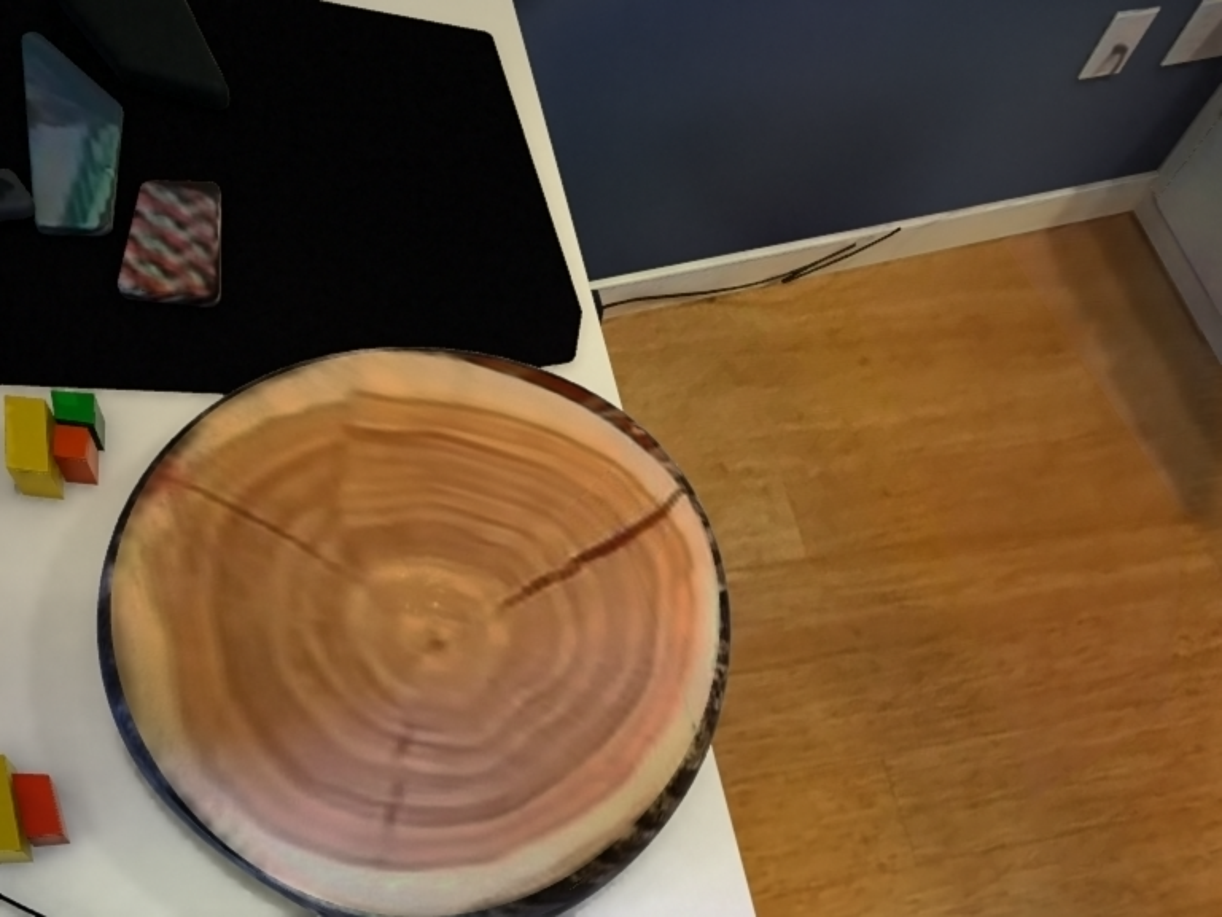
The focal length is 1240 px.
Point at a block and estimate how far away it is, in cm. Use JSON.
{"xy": [31, 799], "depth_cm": 68.0}
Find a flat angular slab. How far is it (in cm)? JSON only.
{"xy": [93, 129], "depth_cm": 92.5}
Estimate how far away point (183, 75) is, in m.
0.943
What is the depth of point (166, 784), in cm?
65.2
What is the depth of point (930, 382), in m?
1.860
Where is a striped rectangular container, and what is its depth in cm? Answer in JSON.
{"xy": [155, 258], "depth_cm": 87.1}
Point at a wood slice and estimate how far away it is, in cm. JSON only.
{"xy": [354, 529], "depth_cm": 72.8}
